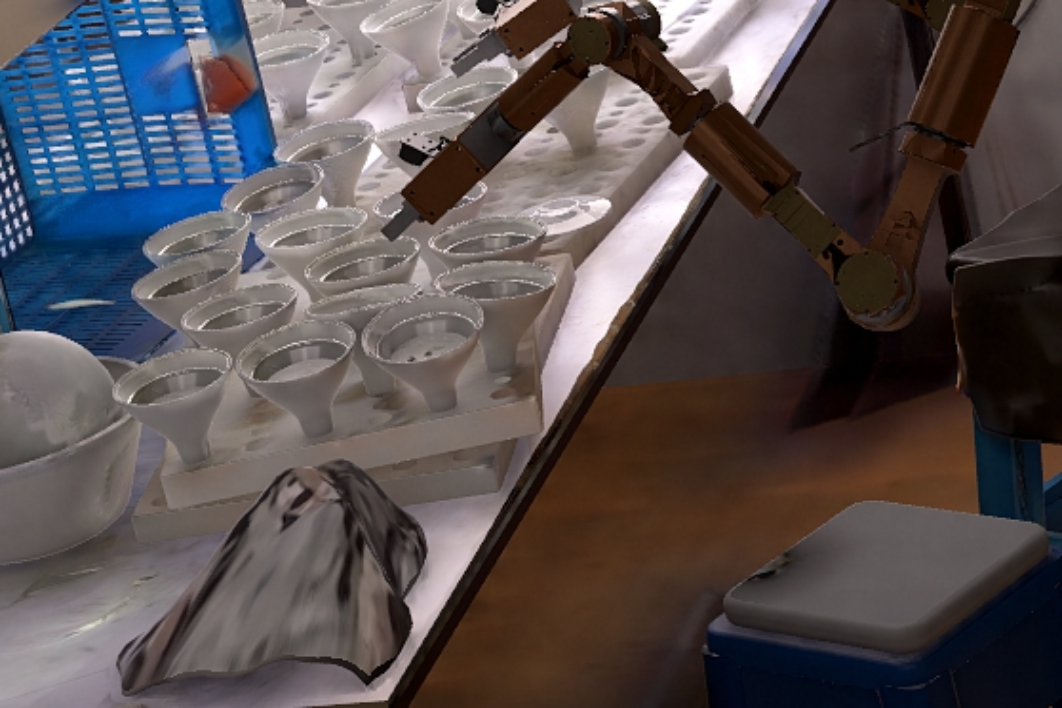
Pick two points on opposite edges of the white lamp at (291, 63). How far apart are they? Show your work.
Physical size ≈ 11.6 cm
Opposite edges: (291, 30), (291, 119)
Apparent size = 119 − 30 = 89 px
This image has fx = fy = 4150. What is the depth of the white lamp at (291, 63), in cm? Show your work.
Depth = focal length × physical size / apparent size = 4150 × 11.6 / 89 = 540.9 cm
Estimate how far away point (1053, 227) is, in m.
4.885
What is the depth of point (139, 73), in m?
4.816
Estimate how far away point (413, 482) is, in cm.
396.7
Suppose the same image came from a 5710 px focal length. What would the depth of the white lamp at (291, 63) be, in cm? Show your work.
Depth = focal length × physical size / apparent size = 5710 × 11.6 / 89 = 744.2 cm
